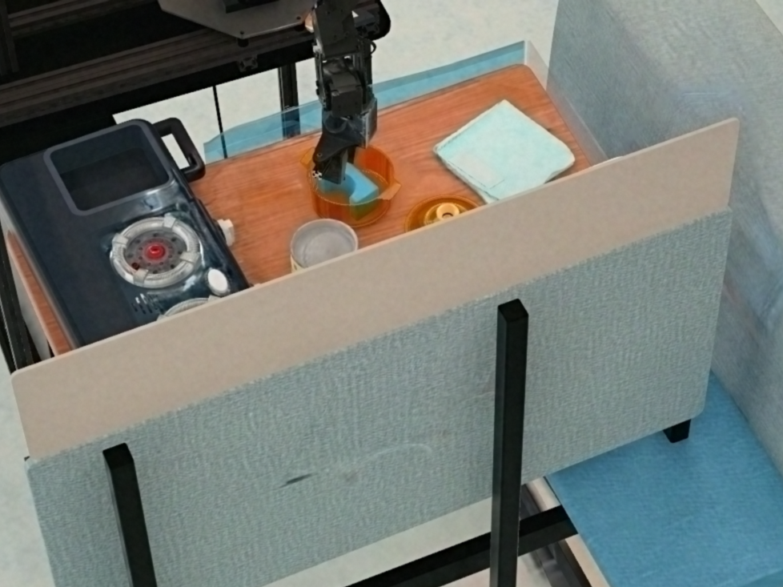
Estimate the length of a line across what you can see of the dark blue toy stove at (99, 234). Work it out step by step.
Actual size ≈ 18.4 cm
Edges: (25, 261), (200, 199)
Apparent size = √((200 - 25)² + (261 - 199)²) = 186 px
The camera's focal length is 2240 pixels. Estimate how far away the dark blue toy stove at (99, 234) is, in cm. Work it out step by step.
Depth = focal length · actual size / apparent size = 2240 · 18.4 / 186 = 221.6 cm
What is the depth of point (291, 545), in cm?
212.0
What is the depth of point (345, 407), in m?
1.994
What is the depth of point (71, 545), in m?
1.965
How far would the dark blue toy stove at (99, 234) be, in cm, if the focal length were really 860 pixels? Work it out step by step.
Depth = focal length · actual size / apparent size = 860 · 18.4 / 186 = 85.1 cm
